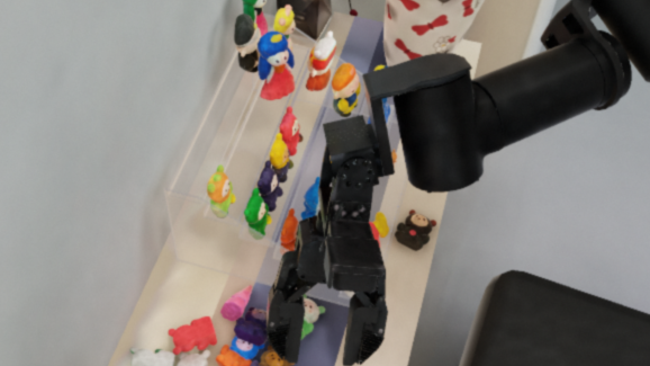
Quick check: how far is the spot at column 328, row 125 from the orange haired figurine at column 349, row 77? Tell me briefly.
roughly 240 mm
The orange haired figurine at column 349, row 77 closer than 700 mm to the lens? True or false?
False.
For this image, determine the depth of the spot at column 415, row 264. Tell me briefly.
Depth: 1064 mm.
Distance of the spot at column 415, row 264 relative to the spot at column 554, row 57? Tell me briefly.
The distance is about 339 mm.
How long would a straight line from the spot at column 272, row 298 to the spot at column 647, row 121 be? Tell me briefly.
About 1208 mm.
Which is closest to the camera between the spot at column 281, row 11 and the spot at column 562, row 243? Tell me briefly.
The spot at column 281, row 11 is closest.
